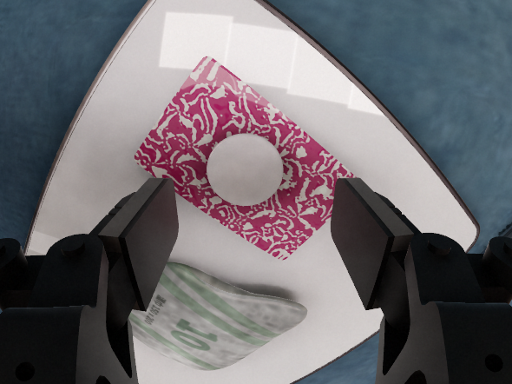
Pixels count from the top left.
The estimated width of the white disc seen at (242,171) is 3 centimeters.
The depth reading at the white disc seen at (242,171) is 10 centimeters.
